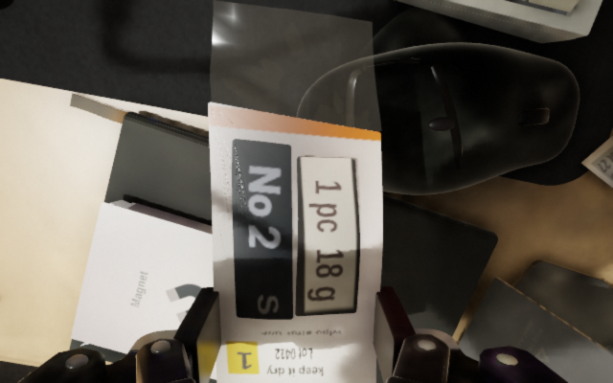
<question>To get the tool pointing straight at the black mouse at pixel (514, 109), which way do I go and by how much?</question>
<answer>0.099 metres to the right; 0.074 metres up.</answer>
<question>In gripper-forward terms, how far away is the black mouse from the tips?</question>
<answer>0.044 metres.</answer>
